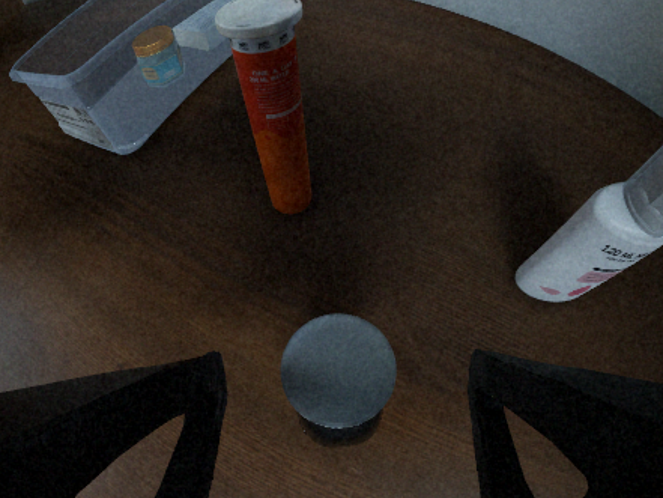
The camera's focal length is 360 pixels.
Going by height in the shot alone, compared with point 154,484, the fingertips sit higher.
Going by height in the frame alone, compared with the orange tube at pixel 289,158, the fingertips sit lower.
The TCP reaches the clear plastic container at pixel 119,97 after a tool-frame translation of 6.2 in left, 4.9 in up and 6.0 in forward.
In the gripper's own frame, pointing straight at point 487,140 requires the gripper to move up.
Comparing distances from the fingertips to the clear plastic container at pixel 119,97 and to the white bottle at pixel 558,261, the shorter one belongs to the white bottle.
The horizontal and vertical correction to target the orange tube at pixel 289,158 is 1.0 in left and 2.5 in up.
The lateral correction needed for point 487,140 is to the right.
